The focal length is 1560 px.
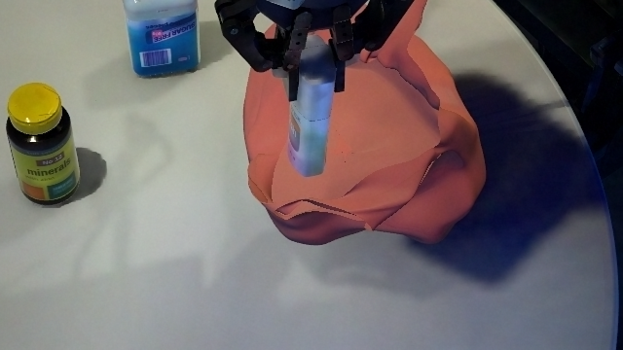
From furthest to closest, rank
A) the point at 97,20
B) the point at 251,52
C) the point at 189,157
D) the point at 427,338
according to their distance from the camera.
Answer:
the point at 97,20, the point at 189,157, the point at 427,338, the point at 251,52

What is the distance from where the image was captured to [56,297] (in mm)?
1219

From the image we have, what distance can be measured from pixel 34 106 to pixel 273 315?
0.243 metres

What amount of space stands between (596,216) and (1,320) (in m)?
0.481

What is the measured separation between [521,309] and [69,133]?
377 millimetres

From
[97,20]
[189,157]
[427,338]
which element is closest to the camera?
[427,338]

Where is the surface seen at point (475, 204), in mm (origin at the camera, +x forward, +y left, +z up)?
(1276, -134, -24)

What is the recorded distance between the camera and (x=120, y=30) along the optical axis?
1.374 metres

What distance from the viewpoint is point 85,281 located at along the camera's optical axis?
122.7 centimetres

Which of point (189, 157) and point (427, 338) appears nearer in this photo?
point (427, 338)

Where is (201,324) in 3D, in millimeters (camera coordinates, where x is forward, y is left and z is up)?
(1207, 85, -115)

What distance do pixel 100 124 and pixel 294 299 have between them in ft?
0.771

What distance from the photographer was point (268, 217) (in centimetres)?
126.5

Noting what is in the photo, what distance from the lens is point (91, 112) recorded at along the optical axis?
1322 millimetres

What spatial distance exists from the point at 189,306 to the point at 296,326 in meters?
0.085

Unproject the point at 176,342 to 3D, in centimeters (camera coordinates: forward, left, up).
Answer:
(119.8, 10.3, -12.9)

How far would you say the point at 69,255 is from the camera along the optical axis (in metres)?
1.241

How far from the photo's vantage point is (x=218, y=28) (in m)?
1.378

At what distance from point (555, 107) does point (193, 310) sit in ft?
1.188

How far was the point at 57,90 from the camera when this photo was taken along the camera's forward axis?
1.335 metres

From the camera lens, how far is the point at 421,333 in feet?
3.957

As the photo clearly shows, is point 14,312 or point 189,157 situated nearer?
point 14,312

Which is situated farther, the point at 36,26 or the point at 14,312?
the point at 36,26
